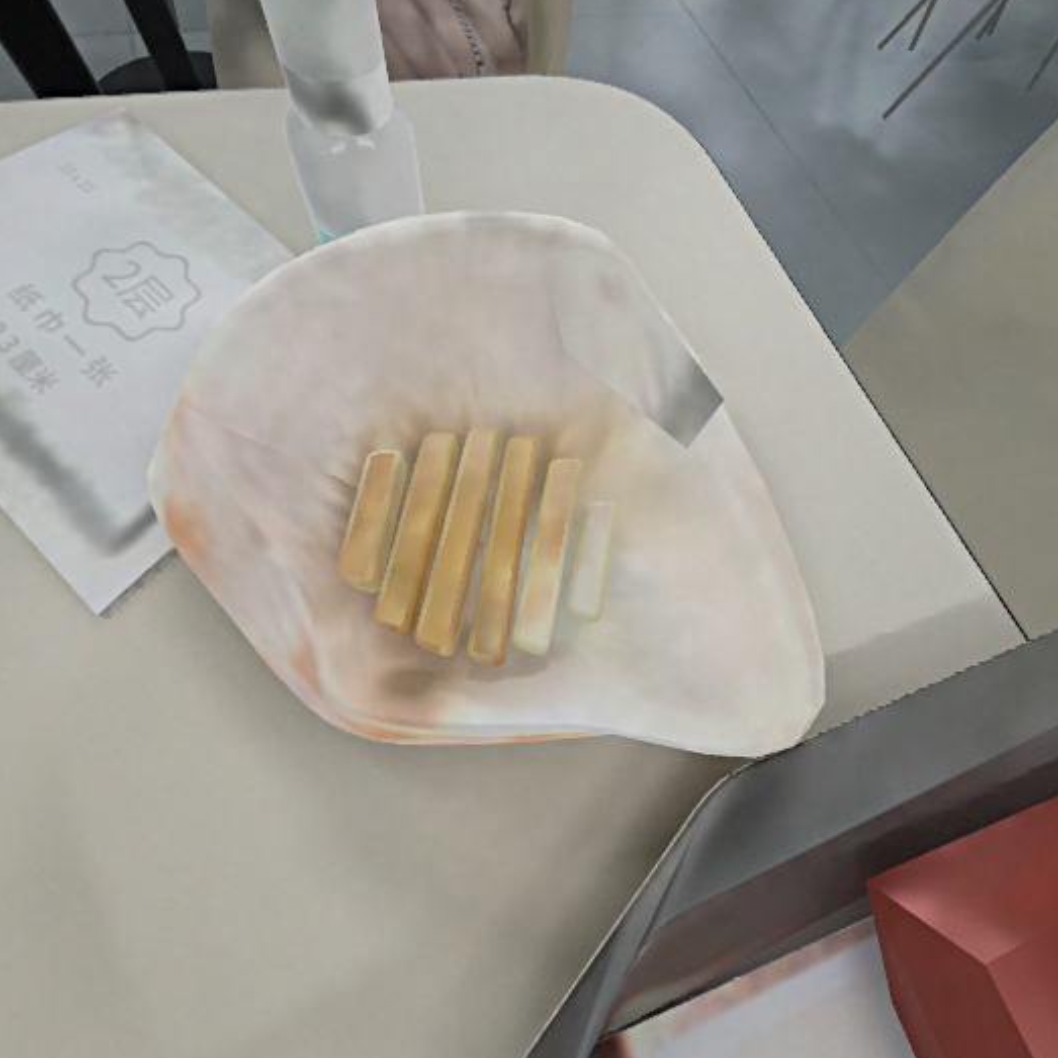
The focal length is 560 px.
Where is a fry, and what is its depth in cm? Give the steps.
Position in the image: (583, 577)
Edges: (582, 618), (597, 501)
Apparent size = √((597 − 582)² + (618 − 501)²) = 118 px
Actual size ≈ 2.9 cm
Distance = focal length × actual size ÷ apparent size = 560 × 2.9 ÷ 118 = 13.8 cm
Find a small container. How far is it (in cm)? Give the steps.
Position in the image: (367, 130)
Edges: (289, 155), (410, 121)
Apparent size = √((410 − 289)² + (155 − 121)²) = 126 px
Actual size ≈ 3.5 cm
Distance = focal length × actual size ÷ apparent size = 560 × 3.5 ÷ 126 = 15.6 cm
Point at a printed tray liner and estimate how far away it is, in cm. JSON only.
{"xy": [812, 1036], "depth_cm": 13.3}
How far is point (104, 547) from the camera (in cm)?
16.0
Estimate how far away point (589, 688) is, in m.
0.116
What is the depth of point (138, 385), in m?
0.182
